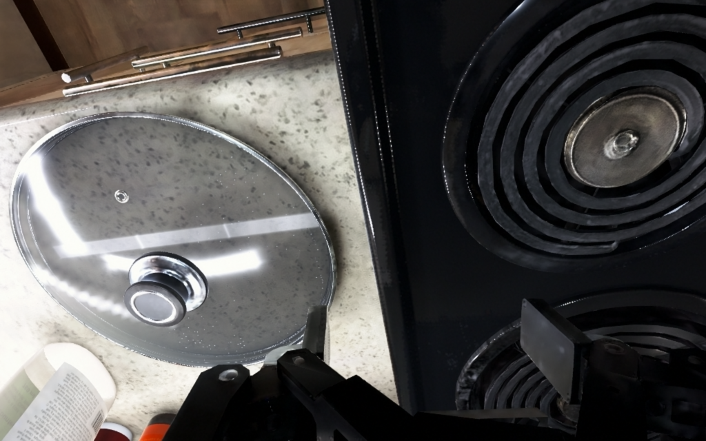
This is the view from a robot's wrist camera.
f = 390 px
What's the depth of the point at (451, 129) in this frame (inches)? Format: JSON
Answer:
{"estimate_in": 8.4}
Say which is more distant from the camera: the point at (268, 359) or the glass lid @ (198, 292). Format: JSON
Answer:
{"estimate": "glass lid @ (198, 292)"}
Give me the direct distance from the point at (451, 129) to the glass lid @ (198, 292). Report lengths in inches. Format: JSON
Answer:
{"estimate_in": 8.9}
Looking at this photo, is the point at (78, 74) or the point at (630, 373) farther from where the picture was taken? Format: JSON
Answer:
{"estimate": "point at (78, 74)"}
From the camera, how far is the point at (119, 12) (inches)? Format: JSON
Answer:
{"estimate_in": 40.2}
